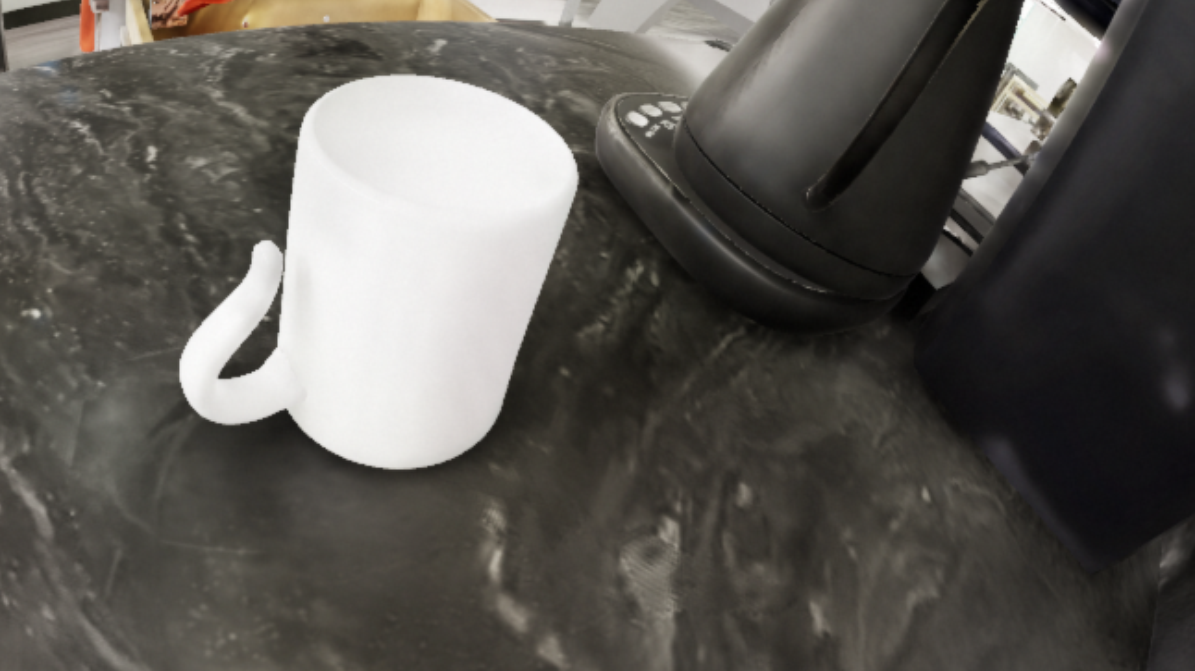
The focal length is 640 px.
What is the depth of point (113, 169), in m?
0.219
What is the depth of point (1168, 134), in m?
0.147
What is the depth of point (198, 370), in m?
0.134
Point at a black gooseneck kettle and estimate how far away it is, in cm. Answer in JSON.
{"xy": [837, 109], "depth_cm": 21.1}
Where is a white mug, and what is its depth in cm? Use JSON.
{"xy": [378, 233], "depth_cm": 11.9}
